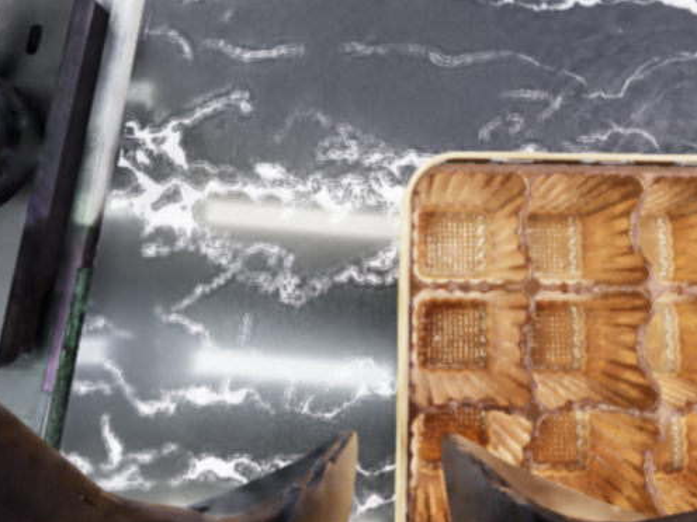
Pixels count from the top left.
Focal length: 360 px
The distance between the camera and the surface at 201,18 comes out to 210 millimeters.
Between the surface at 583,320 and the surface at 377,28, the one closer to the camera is the surface at 583,320.
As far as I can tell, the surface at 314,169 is 193 millimeters from the camera.
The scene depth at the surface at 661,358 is 149 millimeters.
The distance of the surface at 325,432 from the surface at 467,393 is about 80 millimeters.
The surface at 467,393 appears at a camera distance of 131 millimeters.
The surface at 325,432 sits 178 millimeters from the camera.
